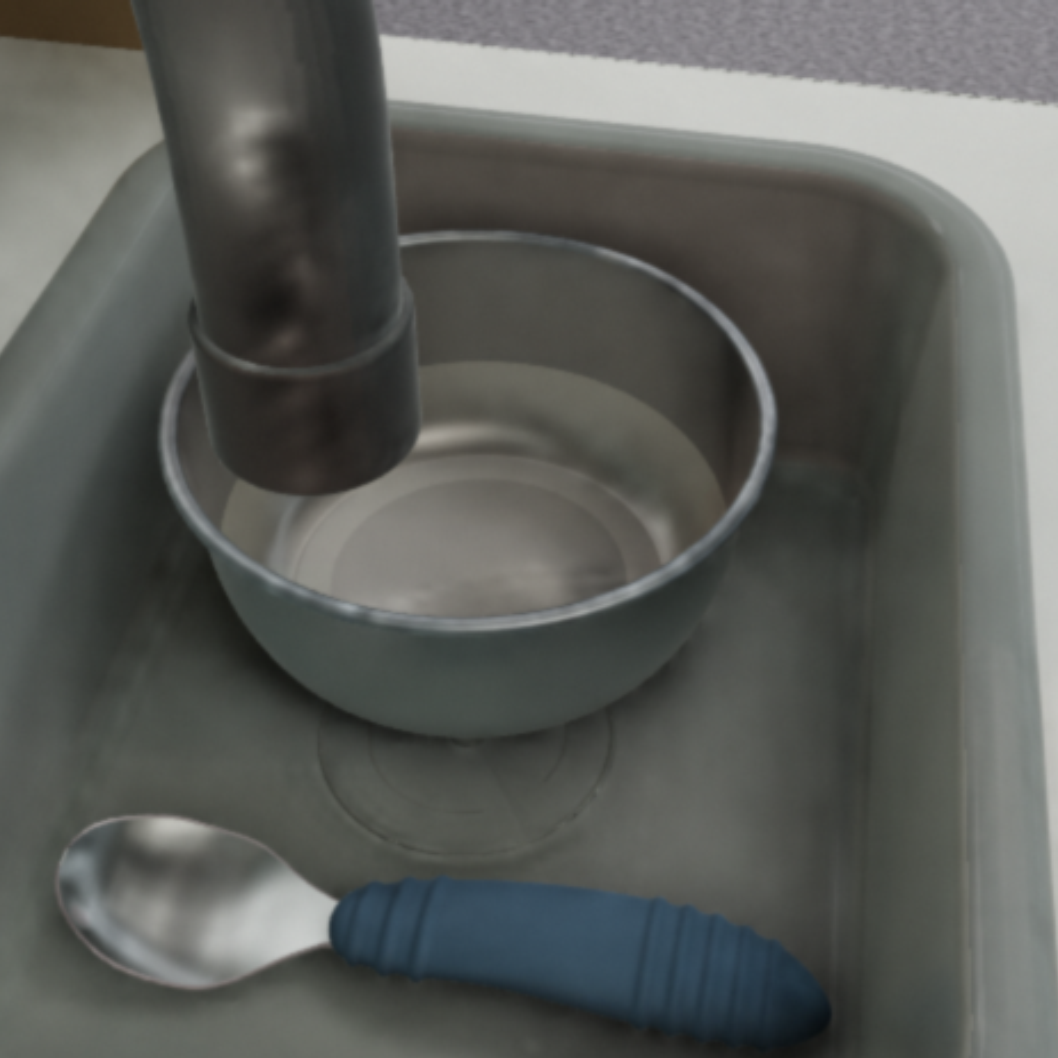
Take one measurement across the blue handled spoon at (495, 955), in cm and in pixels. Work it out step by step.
Real span ≈ 13.5 cm
Endpoints: (54, 882), (831, 1011)
Span in the image = √((831 − 54)² + (1011 − 882)²) = 788 px
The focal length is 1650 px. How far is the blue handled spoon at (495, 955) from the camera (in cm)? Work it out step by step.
Distance from the camera = focal length × real span / span in the image = 1650 × 13.5 / 788 = 28.3 cm
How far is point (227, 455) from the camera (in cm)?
17.5
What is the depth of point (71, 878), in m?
0.286
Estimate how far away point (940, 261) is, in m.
0.331
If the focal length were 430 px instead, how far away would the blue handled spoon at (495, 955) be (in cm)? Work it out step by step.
Distance from the camera = focal length × real span / span in the image = 430 × 13.5 / 788 = 7.4 cm
